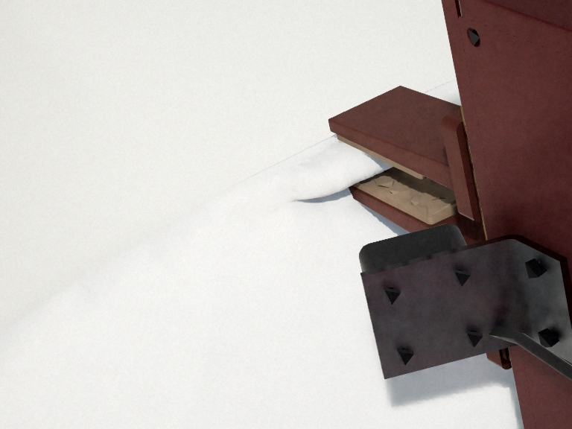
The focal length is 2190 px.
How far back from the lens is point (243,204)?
roughly 56.5cm
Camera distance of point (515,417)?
roughly 55.4cm
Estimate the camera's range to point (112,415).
roughly 54.1cm
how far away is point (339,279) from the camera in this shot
roughly 56.4cm
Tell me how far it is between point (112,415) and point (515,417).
roughly 10.2cm
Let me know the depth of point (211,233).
roughly 56.4cm
